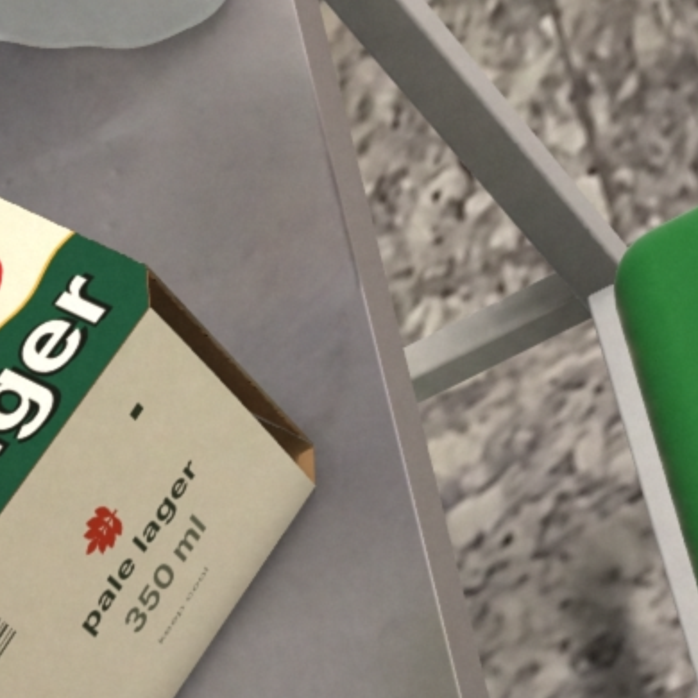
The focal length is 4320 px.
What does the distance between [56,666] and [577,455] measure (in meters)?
1.18

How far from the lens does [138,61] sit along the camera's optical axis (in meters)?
2.42

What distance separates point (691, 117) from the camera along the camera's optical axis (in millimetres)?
3349

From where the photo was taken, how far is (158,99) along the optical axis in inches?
94.22

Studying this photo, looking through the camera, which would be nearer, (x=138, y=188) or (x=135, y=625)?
(x=135, y=625)

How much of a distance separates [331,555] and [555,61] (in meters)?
1.34

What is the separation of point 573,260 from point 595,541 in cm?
35.6

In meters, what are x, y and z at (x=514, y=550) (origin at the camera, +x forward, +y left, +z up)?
(3.214, -0.123, -0.150)

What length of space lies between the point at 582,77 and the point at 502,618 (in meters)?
0.48

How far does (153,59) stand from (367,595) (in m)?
0.41

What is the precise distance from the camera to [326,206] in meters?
2.29

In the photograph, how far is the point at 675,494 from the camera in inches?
61.24

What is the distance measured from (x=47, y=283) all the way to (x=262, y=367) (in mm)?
184

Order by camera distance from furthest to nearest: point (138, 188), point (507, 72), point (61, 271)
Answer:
1. point (507, 72)
2. point (138, 188)
3. point (61, 271)

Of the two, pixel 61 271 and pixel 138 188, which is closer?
pixel 61 271

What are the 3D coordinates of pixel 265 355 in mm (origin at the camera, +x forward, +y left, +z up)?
(2254, 43, -3)

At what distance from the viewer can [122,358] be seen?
206.1 cm

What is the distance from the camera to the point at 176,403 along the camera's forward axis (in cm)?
209.8

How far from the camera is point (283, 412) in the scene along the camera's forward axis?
2.18m

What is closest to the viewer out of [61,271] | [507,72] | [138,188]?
[61,271]

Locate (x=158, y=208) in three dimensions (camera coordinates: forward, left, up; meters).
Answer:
(2.349, 0.104, 0.076)

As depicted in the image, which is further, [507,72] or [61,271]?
[507,72]

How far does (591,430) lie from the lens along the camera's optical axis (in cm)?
323.7
